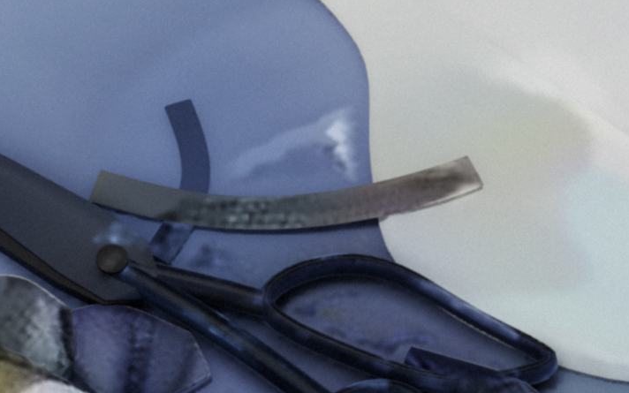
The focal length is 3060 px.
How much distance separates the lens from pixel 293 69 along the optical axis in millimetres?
985

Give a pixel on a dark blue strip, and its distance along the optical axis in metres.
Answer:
[200,170], 0.963 metres

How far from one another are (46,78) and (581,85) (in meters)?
0.171

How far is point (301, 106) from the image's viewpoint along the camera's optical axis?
0.978 m

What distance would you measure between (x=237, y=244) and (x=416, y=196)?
58 mm

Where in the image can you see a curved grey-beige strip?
(306, 204)

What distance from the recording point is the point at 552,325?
0.938 metres

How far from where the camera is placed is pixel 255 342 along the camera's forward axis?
3.031ft

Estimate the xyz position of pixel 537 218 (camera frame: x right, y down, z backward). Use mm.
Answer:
(70, 7, -957)

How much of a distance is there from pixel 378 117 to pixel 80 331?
4.77 inches

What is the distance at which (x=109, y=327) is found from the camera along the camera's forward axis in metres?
0.930

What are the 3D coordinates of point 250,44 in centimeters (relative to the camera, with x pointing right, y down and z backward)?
(-2.1, -4.9, -99.0)

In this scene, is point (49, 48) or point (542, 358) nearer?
point (542, 358)

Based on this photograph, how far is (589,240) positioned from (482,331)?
46mm

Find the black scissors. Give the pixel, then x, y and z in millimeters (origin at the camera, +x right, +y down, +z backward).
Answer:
[10,221], at (-94, 8, -945)

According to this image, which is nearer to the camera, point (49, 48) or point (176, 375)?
point (176, 375)

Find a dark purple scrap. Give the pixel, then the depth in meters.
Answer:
[137,340], 0.927 meters

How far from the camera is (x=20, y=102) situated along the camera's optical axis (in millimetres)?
976

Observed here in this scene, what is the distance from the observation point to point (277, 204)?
3.138ft

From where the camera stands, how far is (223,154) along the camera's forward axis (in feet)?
3.177
